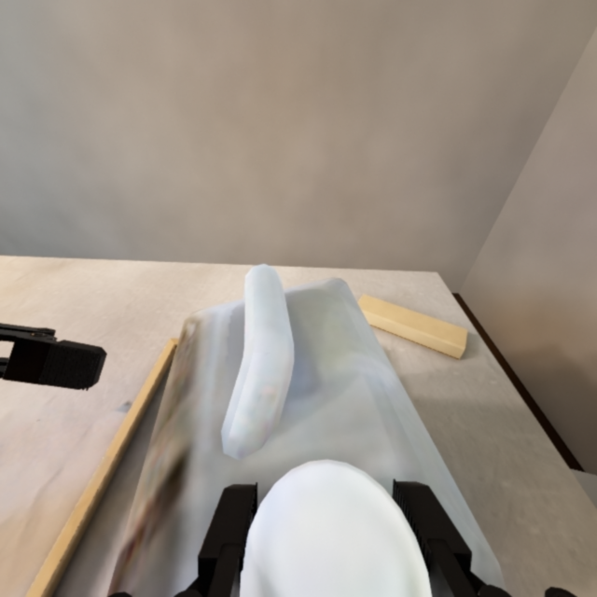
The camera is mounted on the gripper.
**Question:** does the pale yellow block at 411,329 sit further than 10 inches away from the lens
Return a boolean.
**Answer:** true

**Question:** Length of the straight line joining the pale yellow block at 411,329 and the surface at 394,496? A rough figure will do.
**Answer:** 14 inches

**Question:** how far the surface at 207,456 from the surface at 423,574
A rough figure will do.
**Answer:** 3 inches

